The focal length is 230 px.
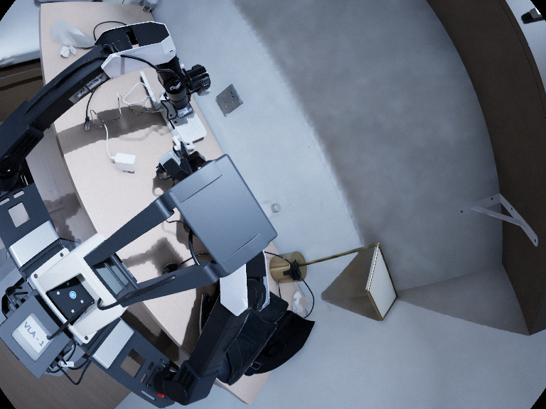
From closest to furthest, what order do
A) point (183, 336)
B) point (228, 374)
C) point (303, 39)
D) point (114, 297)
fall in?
point (114, 297) → point (228, 374) → point (183, 336) → point (303, 39)

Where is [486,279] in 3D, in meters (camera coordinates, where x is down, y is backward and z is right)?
(0.261, -0.508, 0.744)

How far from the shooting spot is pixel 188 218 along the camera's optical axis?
0.533ft

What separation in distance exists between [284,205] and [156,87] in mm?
655

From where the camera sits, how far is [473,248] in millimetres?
552

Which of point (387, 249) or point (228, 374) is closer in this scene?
point (228, 374)

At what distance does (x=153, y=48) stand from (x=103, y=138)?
0.341 m

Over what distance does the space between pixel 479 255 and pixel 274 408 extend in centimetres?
86.6

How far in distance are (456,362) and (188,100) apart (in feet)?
3.579

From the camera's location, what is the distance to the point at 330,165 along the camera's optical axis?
0.696 metres

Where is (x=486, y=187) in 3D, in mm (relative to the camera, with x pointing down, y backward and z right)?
(-51, -470, 649)

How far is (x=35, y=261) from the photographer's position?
0.301 metres

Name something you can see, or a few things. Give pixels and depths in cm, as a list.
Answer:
- white adapter (127, 161): 49.1 cm
- brass desk lamp (382, 289): 67.7 cm

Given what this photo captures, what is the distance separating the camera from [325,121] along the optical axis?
25.21 inches

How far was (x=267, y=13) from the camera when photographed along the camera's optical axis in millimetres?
549

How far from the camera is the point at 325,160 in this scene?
0.696 m

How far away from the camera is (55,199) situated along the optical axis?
80.9cm

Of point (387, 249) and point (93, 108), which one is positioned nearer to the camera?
point (93, 108)
